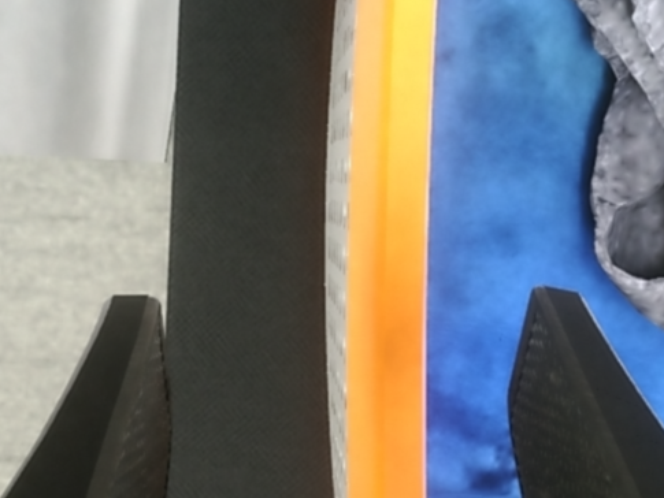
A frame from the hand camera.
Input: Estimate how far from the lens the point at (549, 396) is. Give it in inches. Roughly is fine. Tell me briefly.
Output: Maybe 5 inches.
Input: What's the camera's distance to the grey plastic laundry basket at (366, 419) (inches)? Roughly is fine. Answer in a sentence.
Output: I'd estimate 6 inches.
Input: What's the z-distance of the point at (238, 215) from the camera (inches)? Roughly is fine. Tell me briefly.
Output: Depth: 13 inches.
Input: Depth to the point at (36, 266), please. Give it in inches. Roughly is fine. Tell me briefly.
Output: About 42 inches.
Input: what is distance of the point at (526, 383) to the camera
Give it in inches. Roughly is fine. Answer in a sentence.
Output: The camera is 5 inches from the point at (526, 383).
